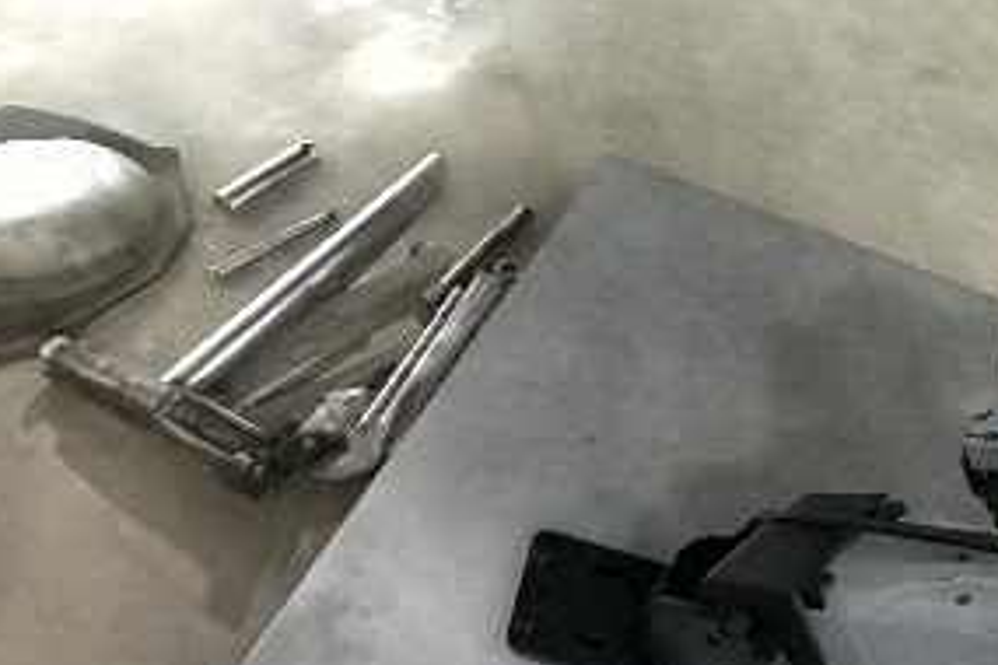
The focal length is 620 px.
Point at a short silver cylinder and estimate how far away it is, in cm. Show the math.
Position in the image: (236, 197)
Edges: (217, 209), (314, 150)
Apparent size = √((314 − 217)² + (209 − 150)²) = 114 px
Real size ≈ 11.1 cm
Distance from the camera = focal length × real size ÷ apparent size = 620 × 11.1 ÷ 114 = 60.4 cm
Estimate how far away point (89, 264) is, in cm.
47.8
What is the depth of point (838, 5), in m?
1.167
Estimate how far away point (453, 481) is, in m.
0.403
